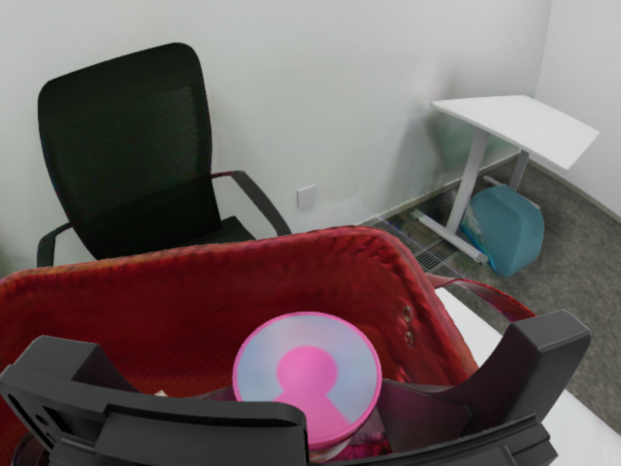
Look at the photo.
Pixel column 80, row 336 is how far from the camera?
21.1 centimeters

Pixel column 148, row 323 is how far from the camera?
21.8 centimeters

How far from the camera would you say pixel column 353, row 136 is?
124.3 centimeters

